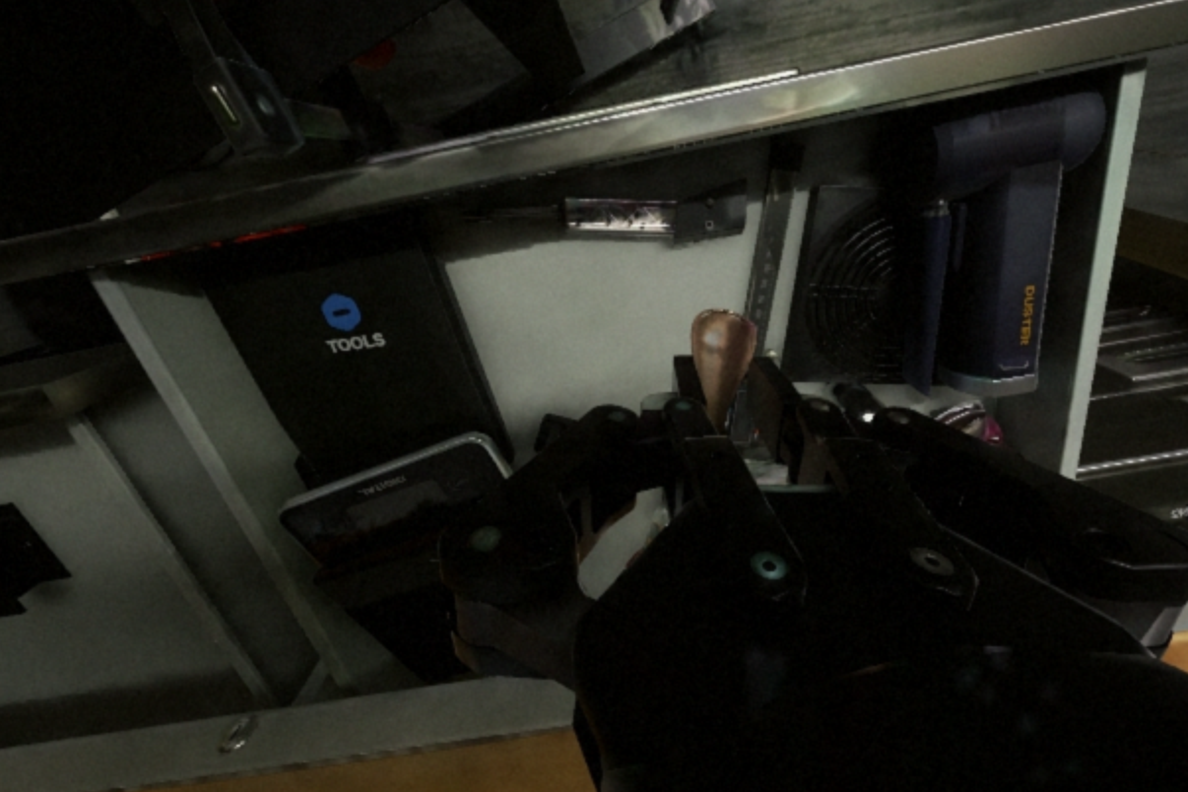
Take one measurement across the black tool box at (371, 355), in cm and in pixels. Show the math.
Real span ≈ 13.4 cm
Edge pixels: (264, 396), (464, 320)
Apparent span = sqrt((464 - 264)^2 + (396 - 320)^2) = 214 px
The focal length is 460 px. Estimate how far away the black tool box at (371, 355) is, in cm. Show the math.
Depth = focal length * real span / apparent span = 460 * 13.4 / 214 = 28.8 cm
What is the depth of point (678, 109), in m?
0.195
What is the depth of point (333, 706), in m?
0.304
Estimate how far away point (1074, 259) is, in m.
0.247
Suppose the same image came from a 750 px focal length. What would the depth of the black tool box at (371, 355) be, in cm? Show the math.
Depth = focal length * real span / apparent span = 750 * 13.4 / 214 = 47.0 cm
